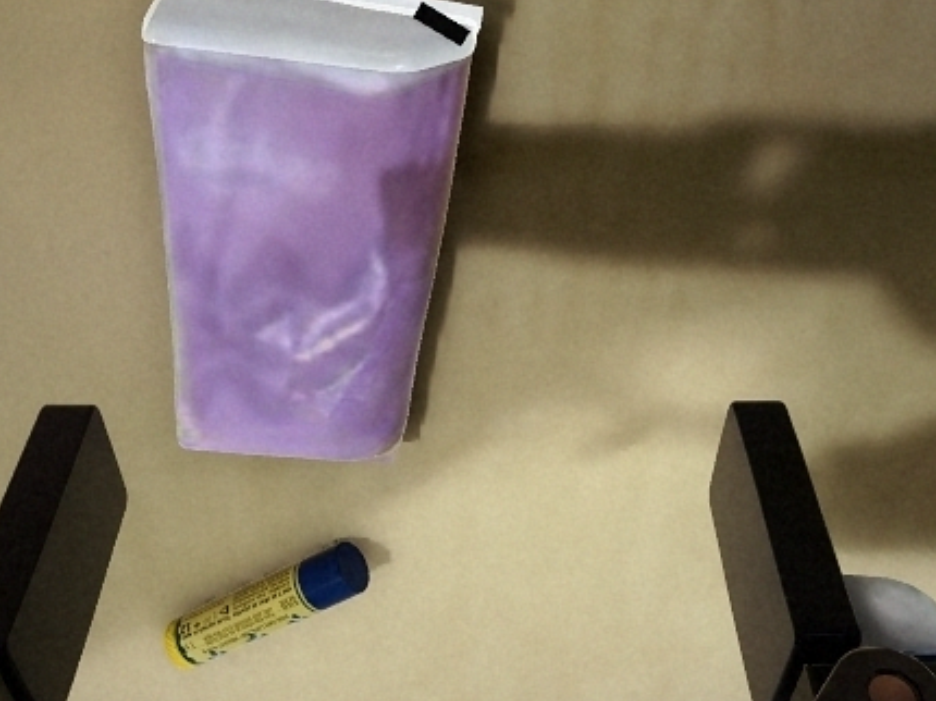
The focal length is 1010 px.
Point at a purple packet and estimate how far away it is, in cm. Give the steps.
Location: (305, 299)
Endpoints: (161, 194), (439, 244)
Size in the image = √((439 − 161)² + (244 − 194)²) = 282 px
Actual size ≈ 5.7 cm
Depth = focal length × actual size ÷ size in the image = 1010 × 5.7 ÷ 282 = 20.4 cm
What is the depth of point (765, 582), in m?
0.122
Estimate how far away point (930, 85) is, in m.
0.204
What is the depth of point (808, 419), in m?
0.265
